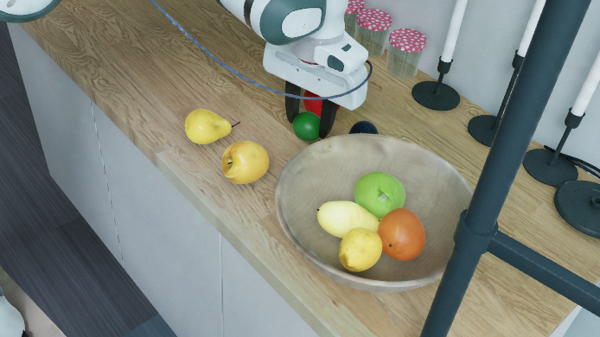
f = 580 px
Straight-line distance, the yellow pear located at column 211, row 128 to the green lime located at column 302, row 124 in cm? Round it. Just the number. 17
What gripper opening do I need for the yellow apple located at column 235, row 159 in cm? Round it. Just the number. 8
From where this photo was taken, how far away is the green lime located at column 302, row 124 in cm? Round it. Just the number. 108
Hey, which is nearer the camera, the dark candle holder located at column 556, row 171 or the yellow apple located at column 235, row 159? yellow apple
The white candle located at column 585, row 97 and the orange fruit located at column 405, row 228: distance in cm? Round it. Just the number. 43
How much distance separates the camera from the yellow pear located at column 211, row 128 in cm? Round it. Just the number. 109
